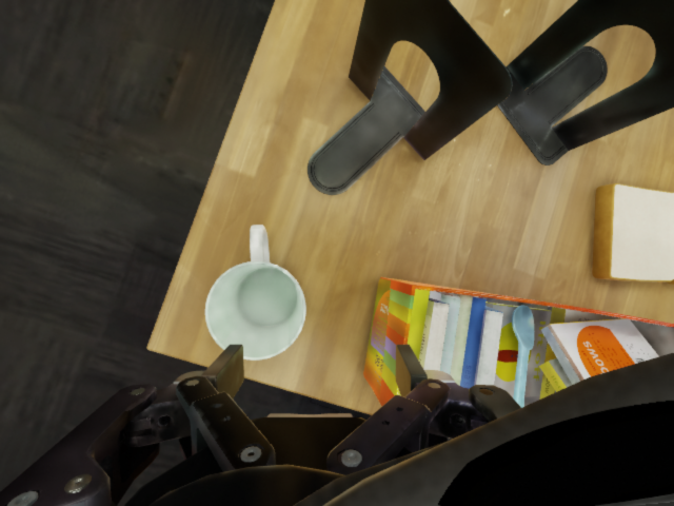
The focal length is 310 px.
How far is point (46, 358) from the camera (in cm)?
95.6
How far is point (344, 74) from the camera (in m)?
0.326
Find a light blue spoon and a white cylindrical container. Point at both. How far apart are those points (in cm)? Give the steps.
Light blue spoon: at (520, 318), depth ≈ 30.6 cm
White cylindrical container: at (242, 294), depth ≈ 30.6 cm
Offset in the image plane ≈ 27.5 cm
Depth offset = 30.6 − 30.6 = 0.0 cm
Straight-line distance = √(offset in the image plane² + depth offset²) = √(27.5² + 0.0²) = 27.5 cm
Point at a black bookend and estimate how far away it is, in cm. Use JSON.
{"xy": [410, 21], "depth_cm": 20.7}
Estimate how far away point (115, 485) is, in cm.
9.8
